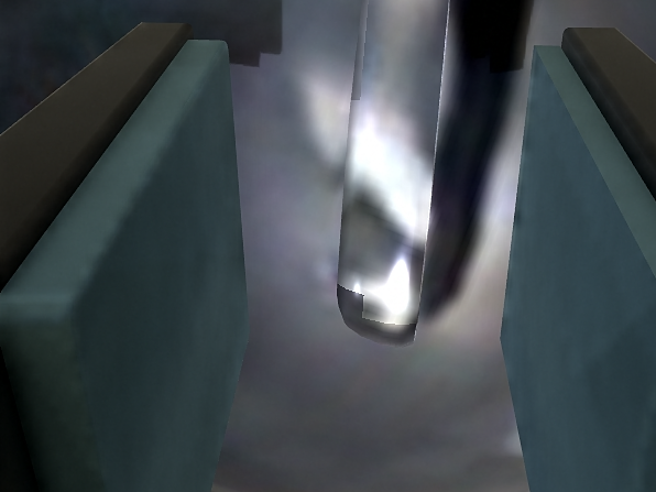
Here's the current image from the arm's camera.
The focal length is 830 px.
**Question:** Which horizontal and vertical shift centers the end effector on the spot at 48,10 (inches)?
**Answer:** Left: 1.9in, up: 0.1in.

**Question:** Up or down from the gripper's aim in the wrist cam: how far to the spot at 293,406 (inches)?
**Answer:** Down: 2.0in.

**Question:** Is the spot at 293,406 beyond where the jaws end up after a 0.55in advance along their pointing direction? True or false?
**Answer:** True.

**Question:** How much farther forward along the gripper's axis is the spot at 48,10 than the fingertips (inches)?
**Answer:** About 2.2in.

**Question:** need to line the fingers up with the spot at 293,406, which way, left or right?
**Answer:** Left.

